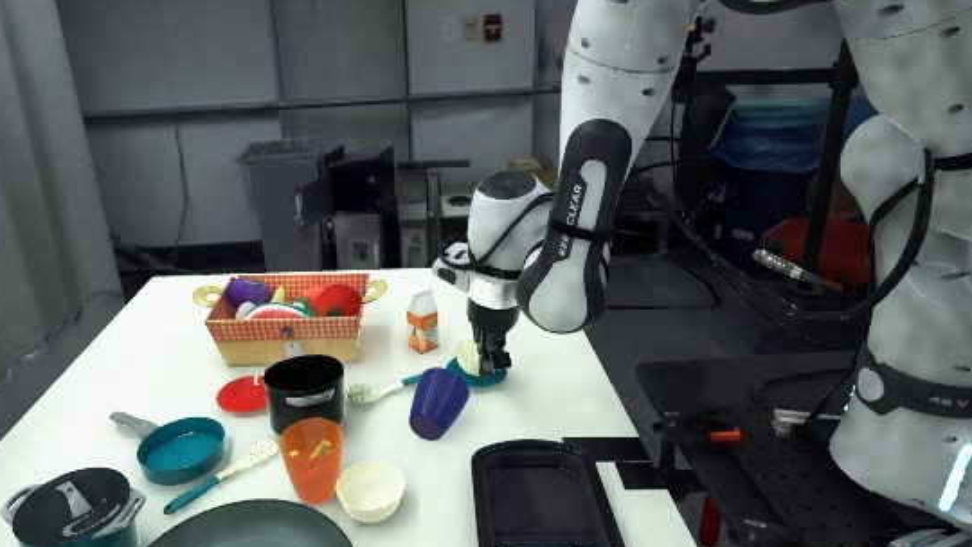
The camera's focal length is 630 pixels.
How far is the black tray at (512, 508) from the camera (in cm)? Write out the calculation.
Physical span: about 15.3 cm
Edge pixels: (477, 537), (617, 525)
Apparent span = sqrt((617 - 477)^2 + (537 - 525)^2) = 141 px
Distance = focal length * physical span / apparent span = 630 * 15.3 / 141 = 68.4 cm
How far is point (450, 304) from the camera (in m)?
1.273
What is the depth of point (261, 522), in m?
0.733
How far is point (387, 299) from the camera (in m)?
1.306
